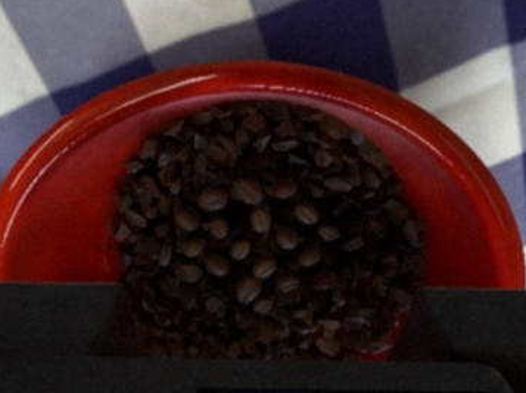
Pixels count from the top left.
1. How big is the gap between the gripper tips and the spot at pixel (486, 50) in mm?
The spot at pixel (486, 50) is 138 mm away.
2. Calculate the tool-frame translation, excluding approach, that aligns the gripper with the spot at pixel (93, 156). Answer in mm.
Move 51 mm to the left and 74 mm up.
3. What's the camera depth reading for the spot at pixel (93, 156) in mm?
I'd say 132 mm.
